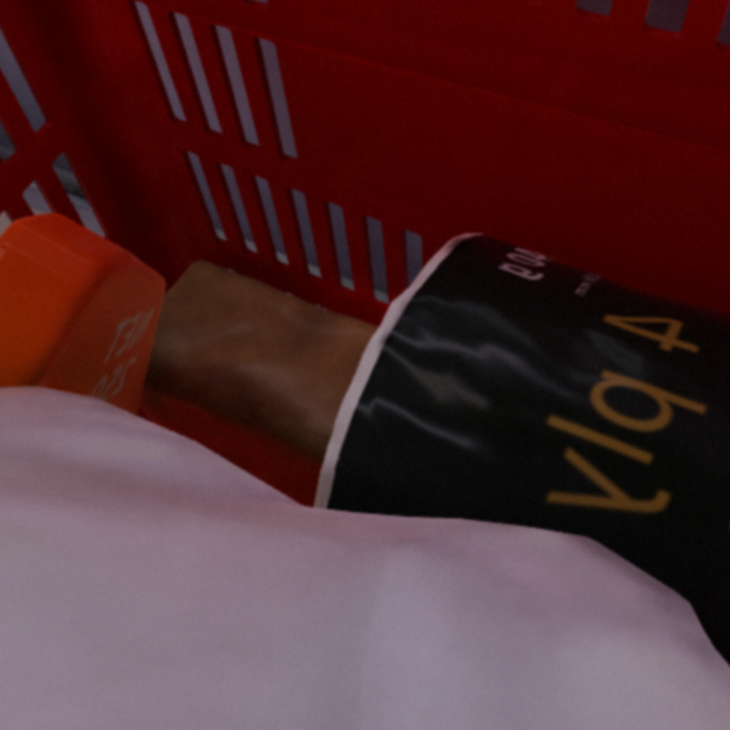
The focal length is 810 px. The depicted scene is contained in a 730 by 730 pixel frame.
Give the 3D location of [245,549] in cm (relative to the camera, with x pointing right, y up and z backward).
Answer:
(-1.3, -2.0, -8.9)

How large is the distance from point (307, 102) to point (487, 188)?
5.6 centimetres

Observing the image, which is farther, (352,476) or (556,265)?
(556,265)

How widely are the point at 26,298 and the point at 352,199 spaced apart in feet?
0.373

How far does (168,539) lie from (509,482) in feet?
0.247

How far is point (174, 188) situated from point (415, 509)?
0.578 feet

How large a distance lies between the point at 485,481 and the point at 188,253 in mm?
198

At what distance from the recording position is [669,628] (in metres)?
0.066

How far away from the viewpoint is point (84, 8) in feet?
0.790

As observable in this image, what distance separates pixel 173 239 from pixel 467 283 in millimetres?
176

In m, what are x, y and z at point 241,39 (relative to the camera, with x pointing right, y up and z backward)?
(-0.034, 0.088, -0.220)

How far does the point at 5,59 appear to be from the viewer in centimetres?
44.8

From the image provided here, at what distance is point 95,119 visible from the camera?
276mm

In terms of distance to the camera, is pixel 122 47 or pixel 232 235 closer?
pixel 122 47

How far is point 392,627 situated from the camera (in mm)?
73

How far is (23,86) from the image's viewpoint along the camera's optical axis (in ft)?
1.511

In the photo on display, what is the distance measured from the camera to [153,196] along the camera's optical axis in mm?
296

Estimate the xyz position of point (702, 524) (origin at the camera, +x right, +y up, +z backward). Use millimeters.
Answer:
(58, -28, -140)

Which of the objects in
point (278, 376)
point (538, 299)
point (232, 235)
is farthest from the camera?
point (232, 235)

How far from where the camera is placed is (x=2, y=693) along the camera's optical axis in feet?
0.240

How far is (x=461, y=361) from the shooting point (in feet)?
0.512

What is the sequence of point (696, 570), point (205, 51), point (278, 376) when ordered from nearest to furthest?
point (696, 570) → point (205, 51) → point (278, 376)

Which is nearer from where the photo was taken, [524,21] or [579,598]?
[579,598]
